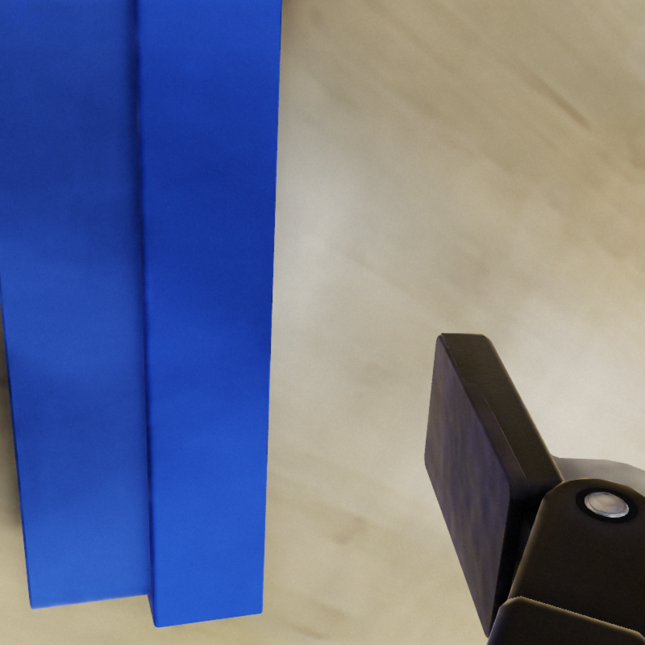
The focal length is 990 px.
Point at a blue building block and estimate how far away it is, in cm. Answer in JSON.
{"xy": [105, 314], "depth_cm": 14.5}
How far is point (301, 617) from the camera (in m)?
0.227
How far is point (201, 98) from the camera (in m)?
0.132
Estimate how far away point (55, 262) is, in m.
0.140
